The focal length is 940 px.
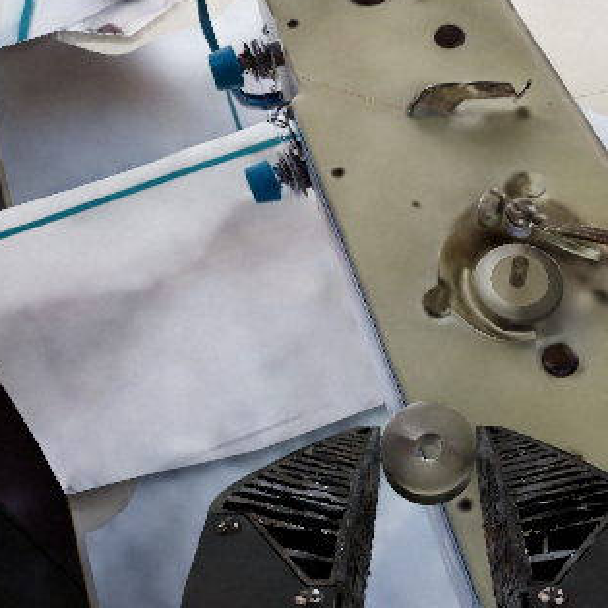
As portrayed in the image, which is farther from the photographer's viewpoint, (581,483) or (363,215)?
(363,215)

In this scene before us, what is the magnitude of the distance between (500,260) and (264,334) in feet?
0.85

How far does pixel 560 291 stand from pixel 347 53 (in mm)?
122

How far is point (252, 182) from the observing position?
0.43 meters

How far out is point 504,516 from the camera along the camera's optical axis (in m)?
0.17

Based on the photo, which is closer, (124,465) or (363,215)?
(363,215)

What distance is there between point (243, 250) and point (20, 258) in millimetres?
130

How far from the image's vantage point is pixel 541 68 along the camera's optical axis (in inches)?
12.90

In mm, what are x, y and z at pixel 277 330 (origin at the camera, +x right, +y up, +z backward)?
(-14, -14, -535)

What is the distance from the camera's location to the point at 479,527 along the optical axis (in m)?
0.26

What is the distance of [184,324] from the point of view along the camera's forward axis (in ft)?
1.78

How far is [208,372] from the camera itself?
1.733ft

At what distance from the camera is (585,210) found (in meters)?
0.30

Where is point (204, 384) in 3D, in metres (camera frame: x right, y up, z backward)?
(-0.053, -0.042, -0.526)

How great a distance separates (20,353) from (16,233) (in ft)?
0.26

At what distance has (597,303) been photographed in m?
0.28

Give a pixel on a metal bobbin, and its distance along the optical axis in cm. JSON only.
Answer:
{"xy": [401, 454], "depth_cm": 21.7}

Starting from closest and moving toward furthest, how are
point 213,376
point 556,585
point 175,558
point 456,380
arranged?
point 556,585, point 456,380, point 175,558, point 213,376
